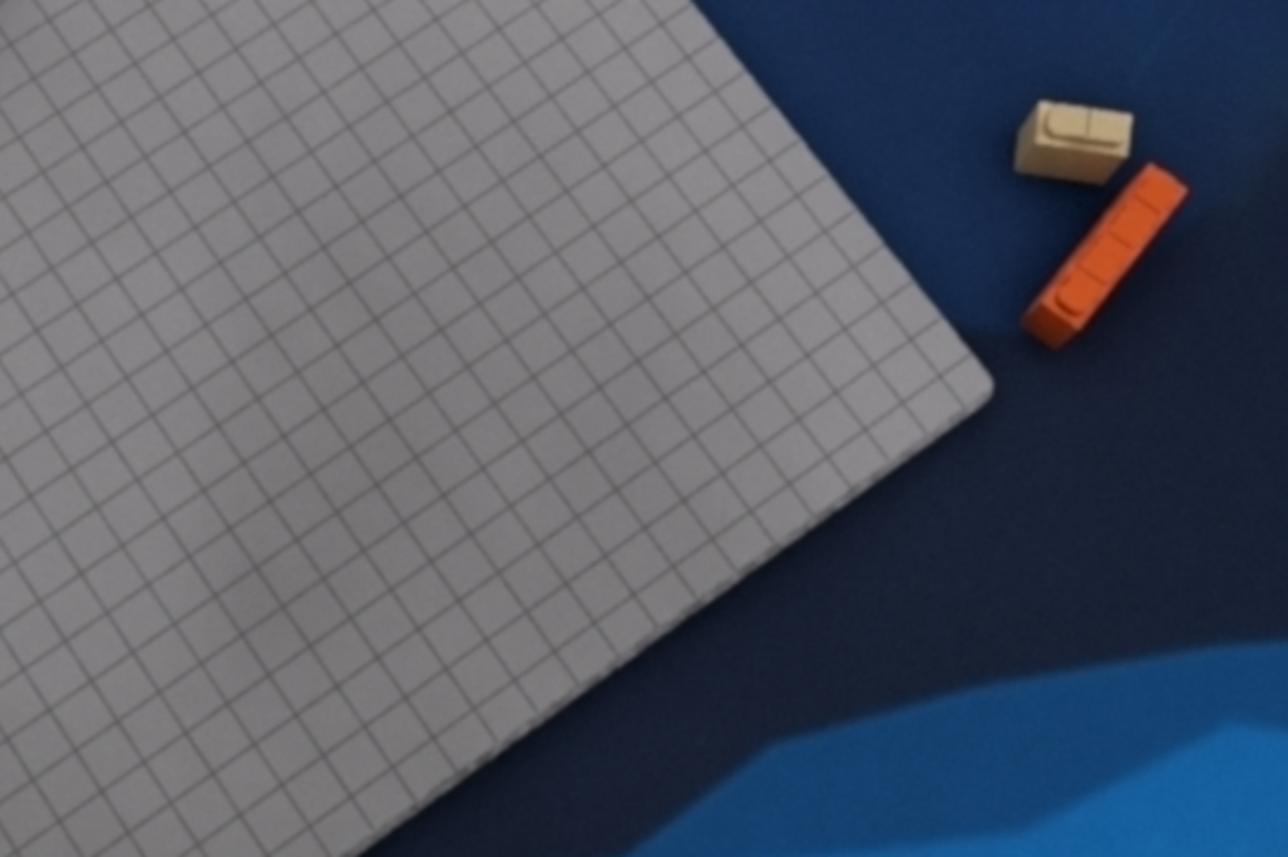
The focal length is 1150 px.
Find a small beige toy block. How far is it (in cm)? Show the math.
Location: (1054, 147)
Edge pixels: (1018, 135), (1126, 150)
Span in pixels = sqrt((1126 - 1018)^2 + (150 - 135)^2) = 109 px
Physical span ≈ 1.8 cm
Distance from the camera = focal length * physical span / span in pixels = 1150 * 1.8 / 109 = 19.0 cm
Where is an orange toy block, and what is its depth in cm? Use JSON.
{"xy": [1156, 190], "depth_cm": 19.2}
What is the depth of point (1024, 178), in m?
0.205
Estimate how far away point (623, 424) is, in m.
0.194
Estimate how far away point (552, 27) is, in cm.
20.4
